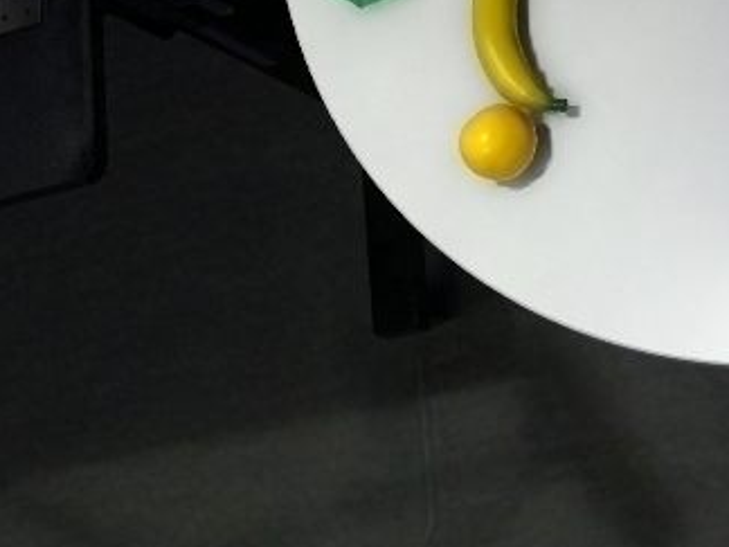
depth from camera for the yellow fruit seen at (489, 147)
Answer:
1.68 meters
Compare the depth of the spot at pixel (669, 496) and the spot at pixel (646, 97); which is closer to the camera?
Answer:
The spot at pixel (646, 97)
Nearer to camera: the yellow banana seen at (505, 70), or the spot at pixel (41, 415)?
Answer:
The yellow banana seen at (505, 70)
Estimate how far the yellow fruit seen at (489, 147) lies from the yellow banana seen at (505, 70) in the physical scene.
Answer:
0.07 meters
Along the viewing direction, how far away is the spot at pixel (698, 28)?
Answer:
1.67 meters
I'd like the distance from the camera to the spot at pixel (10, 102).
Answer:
1.90 meters
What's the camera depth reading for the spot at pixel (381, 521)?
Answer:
2.57 meters
